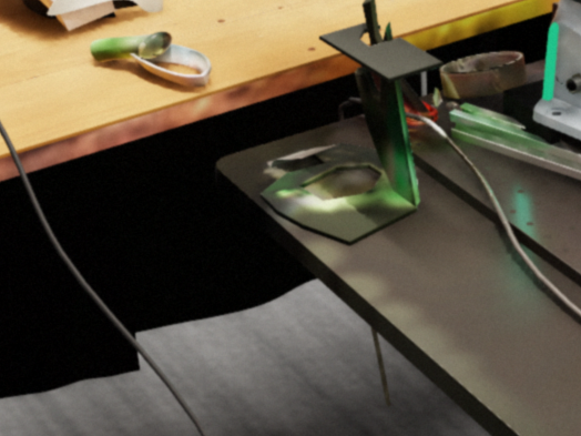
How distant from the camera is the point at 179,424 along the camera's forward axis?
8.866 feet

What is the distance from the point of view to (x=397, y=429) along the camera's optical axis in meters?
2.655

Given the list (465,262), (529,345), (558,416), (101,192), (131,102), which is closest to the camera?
(558,416)

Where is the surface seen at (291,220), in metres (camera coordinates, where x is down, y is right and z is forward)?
(0.002, 0.000, 1.513)

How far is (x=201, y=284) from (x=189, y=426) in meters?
0.312

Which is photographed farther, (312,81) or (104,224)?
(104,224)

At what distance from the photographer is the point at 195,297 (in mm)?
2935

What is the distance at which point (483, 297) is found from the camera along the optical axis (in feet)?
4.559

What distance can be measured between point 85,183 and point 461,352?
1.409 m

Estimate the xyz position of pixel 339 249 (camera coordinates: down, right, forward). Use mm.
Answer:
(26, 42, 1471)

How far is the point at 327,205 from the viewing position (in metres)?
1.527

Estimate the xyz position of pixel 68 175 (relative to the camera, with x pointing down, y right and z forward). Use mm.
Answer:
(-64, -338, 2643)

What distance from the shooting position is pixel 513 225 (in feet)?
4.796

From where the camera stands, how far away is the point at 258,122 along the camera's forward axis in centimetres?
283.0

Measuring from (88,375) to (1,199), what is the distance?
36.2 centimetres

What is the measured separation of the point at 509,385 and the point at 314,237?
0.272 meters

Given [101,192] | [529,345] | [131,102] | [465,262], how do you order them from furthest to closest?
[101,192] → [131,102] → [465,262] → [529,345]

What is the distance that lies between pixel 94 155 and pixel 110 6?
0.764 m

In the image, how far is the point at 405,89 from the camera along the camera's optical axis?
1.652m

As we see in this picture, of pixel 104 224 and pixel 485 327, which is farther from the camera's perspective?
pixel 104 224

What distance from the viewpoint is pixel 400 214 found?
1.505 m

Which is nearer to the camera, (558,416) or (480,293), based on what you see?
(558,416)

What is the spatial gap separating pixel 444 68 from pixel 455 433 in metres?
1.048
